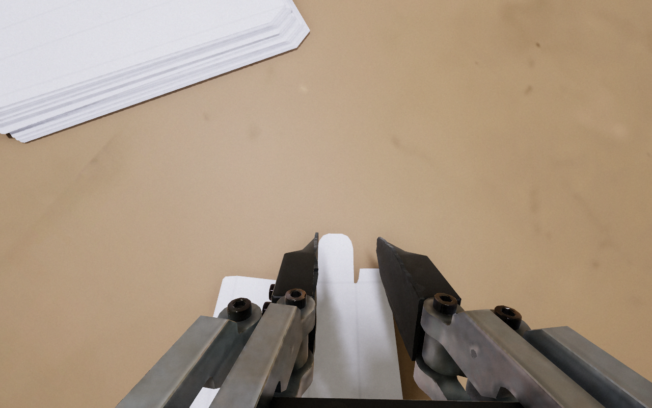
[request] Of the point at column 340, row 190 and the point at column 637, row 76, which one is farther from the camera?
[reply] the point at column 637, row 76
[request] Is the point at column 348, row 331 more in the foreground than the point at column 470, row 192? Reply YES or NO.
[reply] YES
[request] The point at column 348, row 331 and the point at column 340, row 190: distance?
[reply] 8.1 centimetres
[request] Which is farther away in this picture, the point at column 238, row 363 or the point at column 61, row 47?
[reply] the point at column 61, row 47
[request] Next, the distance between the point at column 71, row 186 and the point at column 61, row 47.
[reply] 8.9 centimetres
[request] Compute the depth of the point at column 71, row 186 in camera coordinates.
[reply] 15.4 centimetres
